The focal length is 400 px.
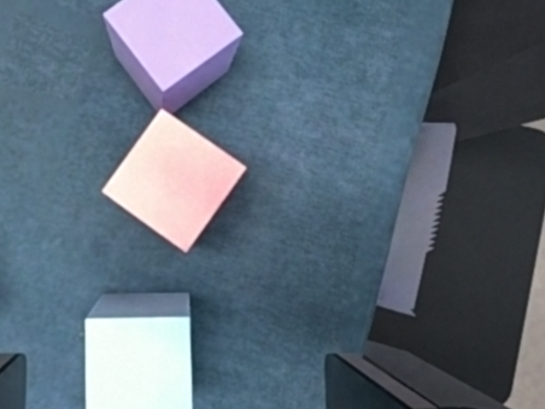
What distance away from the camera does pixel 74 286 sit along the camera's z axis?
0.30 meters

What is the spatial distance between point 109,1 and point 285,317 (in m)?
0.31

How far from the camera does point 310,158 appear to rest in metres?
0.36

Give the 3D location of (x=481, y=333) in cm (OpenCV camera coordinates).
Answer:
(40.3, 27.2, 104.6)

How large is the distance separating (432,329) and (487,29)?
0.67 m

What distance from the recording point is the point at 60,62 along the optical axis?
299mm

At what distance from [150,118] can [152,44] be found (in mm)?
78

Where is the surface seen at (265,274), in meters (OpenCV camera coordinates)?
(-0.016, 0.057, 0.345)

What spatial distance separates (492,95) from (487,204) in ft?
1.68

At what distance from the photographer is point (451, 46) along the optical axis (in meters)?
0.61

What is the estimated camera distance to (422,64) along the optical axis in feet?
1.28

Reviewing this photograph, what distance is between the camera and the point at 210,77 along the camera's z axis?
31.5cm

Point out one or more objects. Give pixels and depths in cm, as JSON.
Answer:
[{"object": "light blue cube", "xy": [126, 363], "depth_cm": 24.5}, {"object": "purple cube", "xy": [197, 38], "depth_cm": 26.5}]

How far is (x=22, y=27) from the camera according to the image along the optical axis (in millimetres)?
290

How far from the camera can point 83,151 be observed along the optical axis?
303 mm
